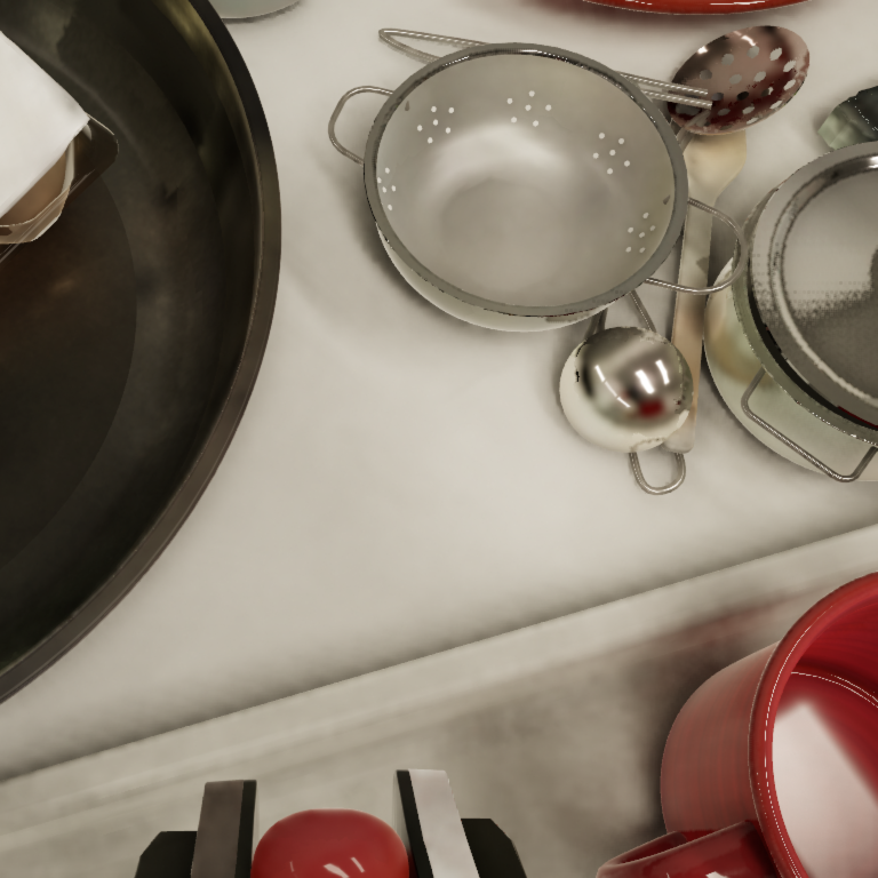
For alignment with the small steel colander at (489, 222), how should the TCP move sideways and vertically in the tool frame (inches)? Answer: Move 2 inches to the right and 3 inches up to align with the small steel colander at (489, 222).
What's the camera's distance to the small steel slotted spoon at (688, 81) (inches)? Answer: Roughly 15 inches from the viewpoint.
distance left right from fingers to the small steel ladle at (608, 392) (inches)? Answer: Close to 4 inches to the right.
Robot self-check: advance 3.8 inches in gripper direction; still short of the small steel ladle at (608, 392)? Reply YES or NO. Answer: YES
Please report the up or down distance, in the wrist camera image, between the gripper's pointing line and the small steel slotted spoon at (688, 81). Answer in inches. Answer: Should be 5 inches up.
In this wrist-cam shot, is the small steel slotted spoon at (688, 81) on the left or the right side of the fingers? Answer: I'm going with right.
